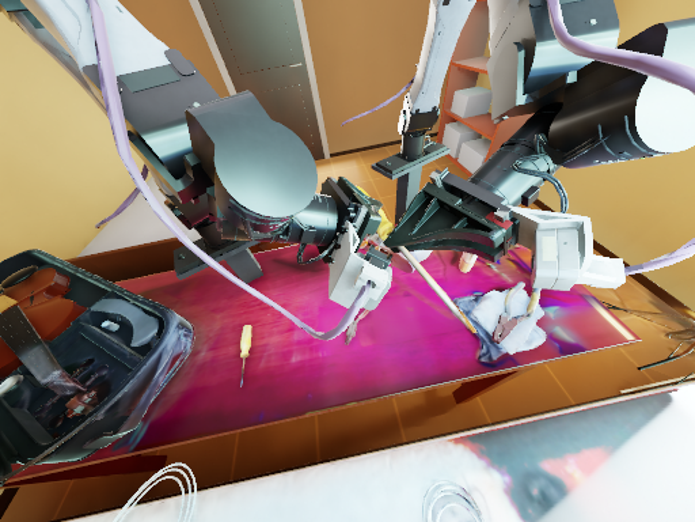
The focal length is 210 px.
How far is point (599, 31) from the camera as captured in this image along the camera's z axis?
173mm

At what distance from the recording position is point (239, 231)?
7.32 inches

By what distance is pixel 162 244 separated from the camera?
1.32 metres

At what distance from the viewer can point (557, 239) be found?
0.16 meters

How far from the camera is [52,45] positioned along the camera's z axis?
0.22 meters

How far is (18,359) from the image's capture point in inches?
16.26

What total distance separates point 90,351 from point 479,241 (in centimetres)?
72.5

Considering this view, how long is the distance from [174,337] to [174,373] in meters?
0.07

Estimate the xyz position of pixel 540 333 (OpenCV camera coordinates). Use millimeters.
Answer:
(339, 127, 374)

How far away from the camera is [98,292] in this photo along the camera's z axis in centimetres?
58.4

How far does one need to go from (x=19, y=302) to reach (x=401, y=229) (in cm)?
89.1

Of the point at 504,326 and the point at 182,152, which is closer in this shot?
the point at 182,152

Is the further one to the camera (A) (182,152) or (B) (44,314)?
(B) (44,314)

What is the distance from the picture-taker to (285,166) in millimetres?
126

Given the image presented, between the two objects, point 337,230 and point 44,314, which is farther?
point 44,314

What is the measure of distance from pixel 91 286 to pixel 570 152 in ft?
3.33

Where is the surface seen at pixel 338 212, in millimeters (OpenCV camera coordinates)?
(-9, -50, 221)
